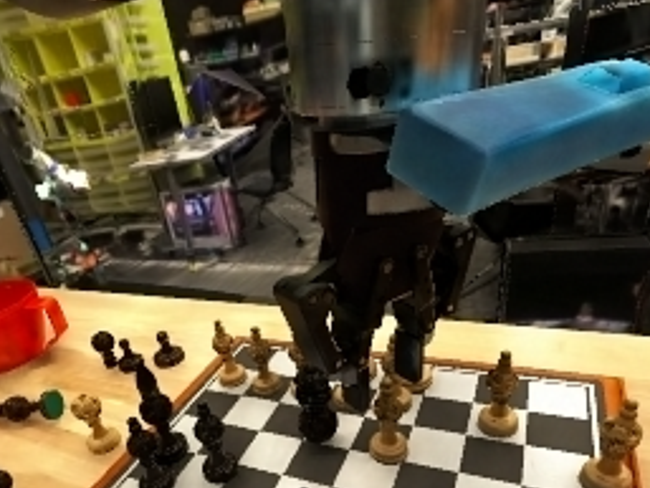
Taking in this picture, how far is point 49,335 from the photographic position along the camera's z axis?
0.622 meters

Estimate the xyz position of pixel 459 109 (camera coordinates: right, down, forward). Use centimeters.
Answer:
(4.2, -3.7, 17.8)

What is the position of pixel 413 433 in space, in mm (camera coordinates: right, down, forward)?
(68, 155, 350)

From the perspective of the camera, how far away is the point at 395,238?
0.275 m

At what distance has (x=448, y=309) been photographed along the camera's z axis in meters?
0.317

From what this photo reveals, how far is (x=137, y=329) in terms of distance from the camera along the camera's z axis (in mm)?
608

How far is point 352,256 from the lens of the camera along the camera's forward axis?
10.15 inches

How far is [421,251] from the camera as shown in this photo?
28.0 cm

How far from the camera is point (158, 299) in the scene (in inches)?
27.37

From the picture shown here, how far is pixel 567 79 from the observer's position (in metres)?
0.222

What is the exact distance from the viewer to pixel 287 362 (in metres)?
0.462
